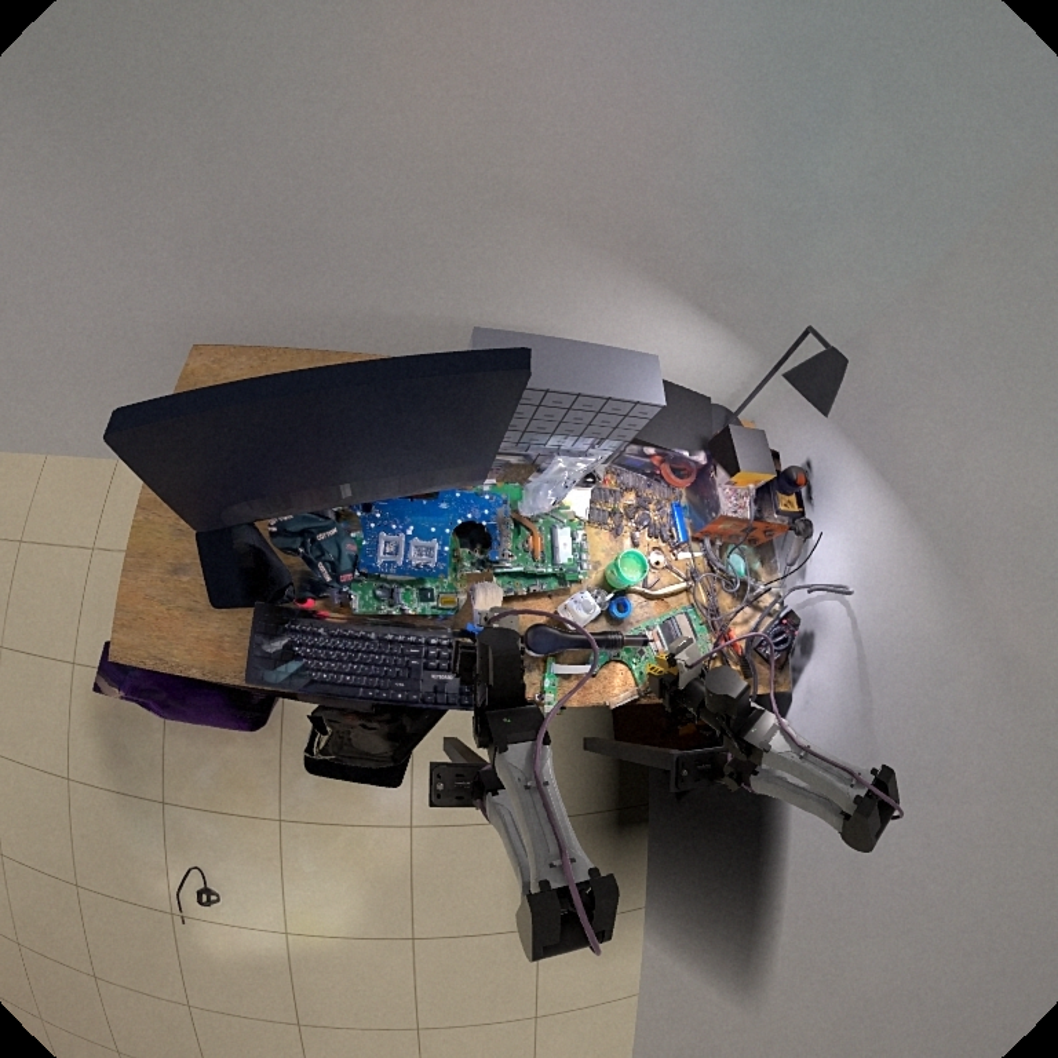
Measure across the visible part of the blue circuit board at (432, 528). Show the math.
Physical size ≈ 14.7 cm
Edges: (428, 497), (440, 578)
Apparent size = √((440 - 428)² + (578 - 497)²) = 82 px
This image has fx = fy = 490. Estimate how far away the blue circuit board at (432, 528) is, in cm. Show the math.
Depth = focal length · physical size / apparent size = 490 · 14.7 / 82 = 87.8 cm
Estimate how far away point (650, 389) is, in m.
0.78
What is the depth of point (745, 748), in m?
0.66
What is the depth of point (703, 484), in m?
0.99
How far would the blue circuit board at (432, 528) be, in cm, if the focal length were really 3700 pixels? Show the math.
Depth = focal length · physical size / apparent size = 3700 · 14.7 / 82 = 663.3 cm
